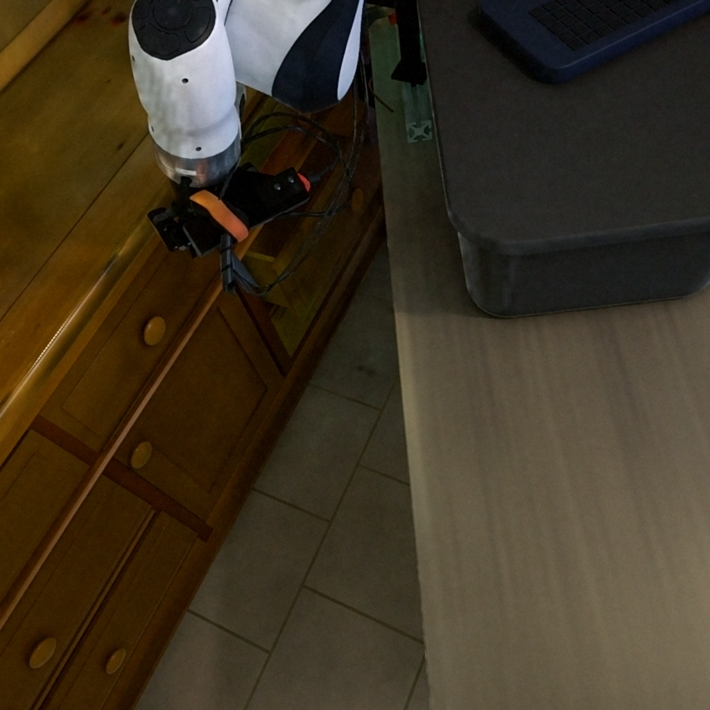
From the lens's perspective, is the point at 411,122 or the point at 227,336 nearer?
the point at 411,122

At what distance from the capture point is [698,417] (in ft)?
2.407

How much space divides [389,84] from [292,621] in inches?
43.07

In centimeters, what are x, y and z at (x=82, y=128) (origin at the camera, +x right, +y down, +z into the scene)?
(-40.4, -33.5, 95.0)

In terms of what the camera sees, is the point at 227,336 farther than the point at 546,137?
Yes

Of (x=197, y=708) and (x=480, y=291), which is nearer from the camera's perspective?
(x=480, y=291)

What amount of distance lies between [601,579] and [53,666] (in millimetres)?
890

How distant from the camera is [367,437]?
61.54 inches

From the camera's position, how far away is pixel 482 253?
0.707 meters

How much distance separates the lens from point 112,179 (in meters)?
0.888

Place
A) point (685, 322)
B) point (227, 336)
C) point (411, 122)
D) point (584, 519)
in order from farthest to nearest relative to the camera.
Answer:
point (227, 336)
point (411, 122)
point (685, 322)
point (584, 519)

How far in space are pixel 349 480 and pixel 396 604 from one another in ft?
0.966

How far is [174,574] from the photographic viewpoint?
1.331 metres

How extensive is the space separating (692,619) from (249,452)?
1.036 m

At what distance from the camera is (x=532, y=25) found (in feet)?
2.541

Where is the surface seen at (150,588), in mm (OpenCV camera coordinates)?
(-398, 455, 1249)

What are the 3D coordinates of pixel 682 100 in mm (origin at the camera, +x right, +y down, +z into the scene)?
(365, -283, 714)

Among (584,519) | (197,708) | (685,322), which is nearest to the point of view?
(584,519)

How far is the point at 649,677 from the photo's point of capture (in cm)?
62.0

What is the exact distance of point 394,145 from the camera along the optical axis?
100.9cm

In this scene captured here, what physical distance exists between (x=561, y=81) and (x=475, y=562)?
55.8 cm

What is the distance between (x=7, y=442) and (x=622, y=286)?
31.09 inches

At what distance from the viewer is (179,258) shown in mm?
1013
